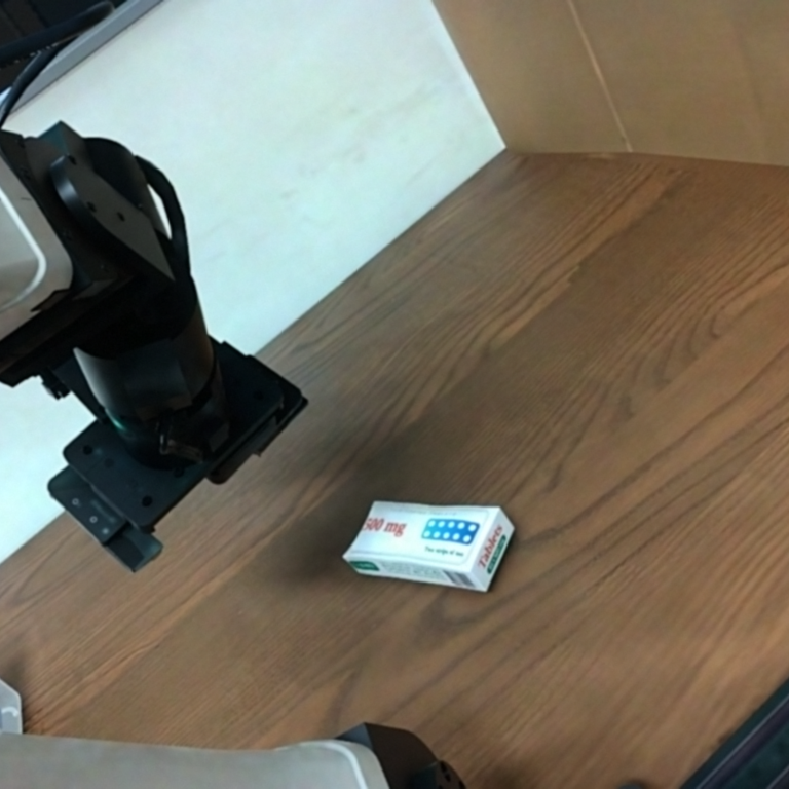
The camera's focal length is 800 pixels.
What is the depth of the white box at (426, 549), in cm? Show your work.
Physical size ≈ 5.1 cm
Edge pixels: (422, 581), (433, 506)
Size in pixels = sqrt((433 - 422)^2 + (581 - 506)^2) = 76 px
Depth = focal length * physical size / size in pixels = 800 * 5.1 / 76 = 53.7 cm
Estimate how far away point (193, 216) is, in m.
0.921
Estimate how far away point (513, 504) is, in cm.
56.5
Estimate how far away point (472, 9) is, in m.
0.901
